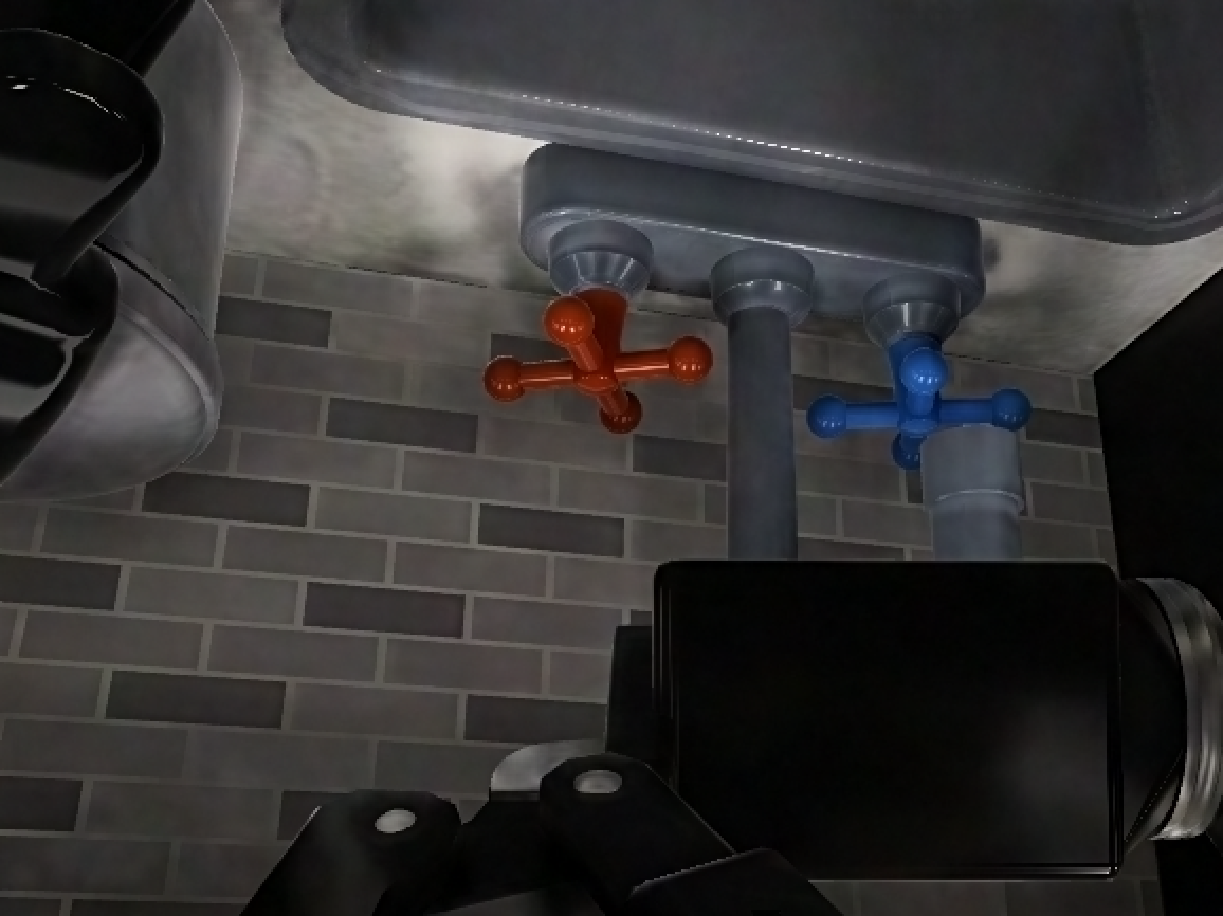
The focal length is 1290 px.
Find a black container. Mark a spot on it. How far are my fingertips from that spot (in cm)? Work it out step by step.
Where the fingertips would meet: pixel (915, 678), depth ~ 17.3 cm
Black container: pixel (822, 766), depth ~ 13.9 cm
Ahead = object depth - fingertip depth = 13.9 - 17.3 = -3.4 cm
Right of the fingertips ~ -1.6 cm
Down from the fingertips ~ 0.5 cm
Straight-line distance = sqrt(ahead**2 + right**2 + down**2) = sqrt((-3.4)**2 + (-1.6)**2 + 0.5**2) = 3.8 cm
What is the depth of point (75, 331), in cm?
22.0
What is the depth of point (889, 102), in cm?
34.0
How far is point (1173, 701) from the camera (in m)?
0.14
